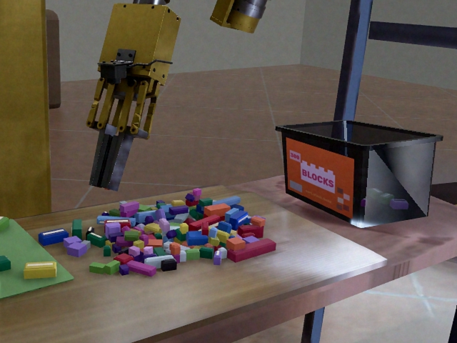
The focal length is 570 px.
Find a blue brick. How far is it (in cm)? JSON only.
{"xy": [193, 239], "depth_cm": 68.6}
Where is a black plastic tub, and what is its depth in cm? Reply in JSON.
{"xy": [340, 164], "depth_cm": 82.1}
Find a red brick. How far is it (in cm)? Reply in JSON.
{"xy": [253, 249], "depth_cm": 68.5}
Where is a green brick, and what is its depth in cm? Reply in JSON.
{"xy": [96, 239], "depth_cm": 68.7}
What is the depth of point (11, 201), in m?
1.12
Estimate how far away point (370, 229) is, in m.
0.82
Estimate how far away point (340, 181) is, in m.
0.83
